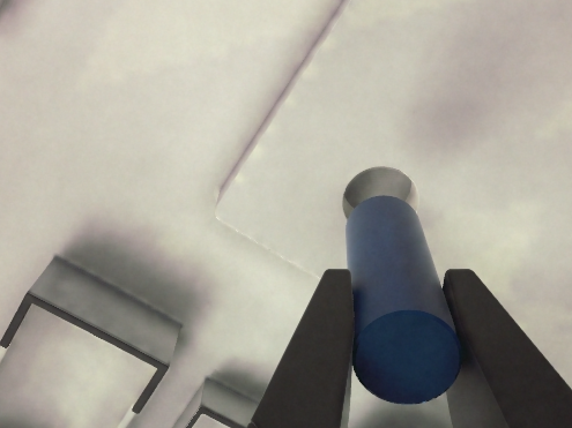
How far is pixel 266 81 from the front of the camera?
17.0cm

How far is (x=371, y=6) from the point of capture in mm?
149

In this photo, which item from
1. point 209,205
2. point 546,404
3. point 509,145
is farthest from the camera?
point 209,205

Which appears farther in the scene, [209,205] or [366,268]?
[209,205]

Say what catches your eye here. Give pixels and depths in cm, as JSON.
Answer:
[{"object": "blue cylinder", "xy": [408, 368], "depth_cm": 9.9}]

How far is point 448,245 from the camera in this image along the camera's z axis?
0.550ft

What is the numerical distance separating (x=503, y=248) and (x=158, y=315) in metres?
0.092

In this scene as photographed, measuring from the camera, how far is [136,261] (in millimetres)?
189

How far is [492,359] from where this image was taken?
0.092m

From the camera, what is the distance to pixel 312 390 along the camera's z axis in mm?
88

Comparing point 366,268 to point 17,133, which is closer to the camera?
point 366,268

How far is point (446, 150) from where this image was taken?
15.9 centimetres

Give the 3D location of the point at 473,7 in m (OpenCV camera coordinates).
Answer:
(0.039, -0.043, 0.148)

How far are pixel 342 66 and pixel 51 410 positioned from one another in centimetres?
13.0

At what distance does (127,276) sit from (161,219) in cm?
1.9

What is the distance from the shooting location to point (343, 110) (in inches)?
6.19

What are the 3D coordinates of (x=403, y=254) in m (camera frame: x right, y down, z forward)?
(0.019, 0.007, 0.114)

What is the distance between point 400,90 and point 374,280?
0.061 metres
